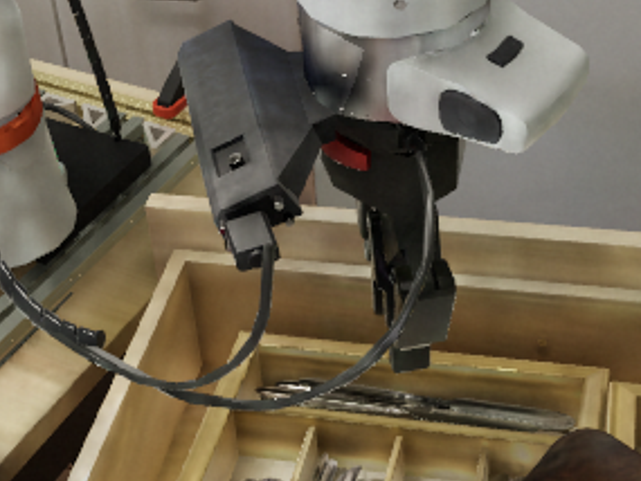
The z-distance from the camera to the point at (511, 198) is 181 centimetres.
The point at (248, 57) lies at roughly 67 centimetres from the camera.
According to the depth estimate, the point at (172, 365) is 112 centimetres from the camera.
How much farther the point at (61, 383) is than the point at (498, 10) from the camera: 55 centimetres.
